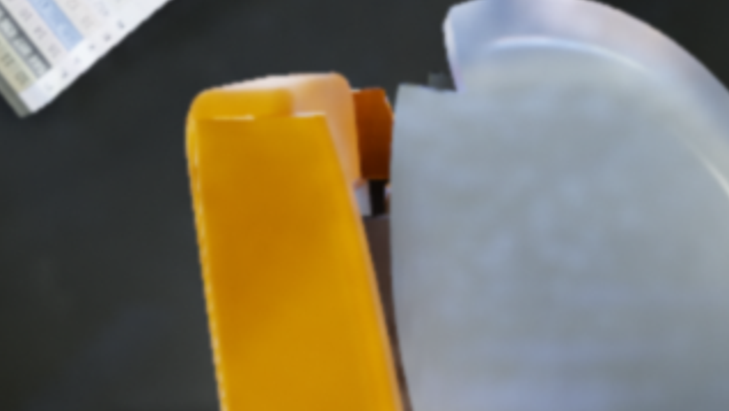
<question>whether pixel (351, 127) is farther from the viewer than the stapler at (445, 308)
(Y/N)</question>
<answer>Y</answer>
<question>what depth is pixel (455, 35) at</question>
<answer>8.6 centimetres</answer>
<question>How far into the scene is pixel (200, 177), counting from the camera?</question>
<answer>8.3 centimetres</answer>
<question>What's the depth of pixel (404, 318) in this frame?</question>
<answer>8.7 centimetres</answer>
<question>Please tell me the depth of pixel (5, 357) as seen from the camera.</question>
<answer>34.1 centimetres</answer>
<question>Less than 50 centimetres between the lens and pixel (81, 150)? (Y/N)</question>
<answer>Y</answer>
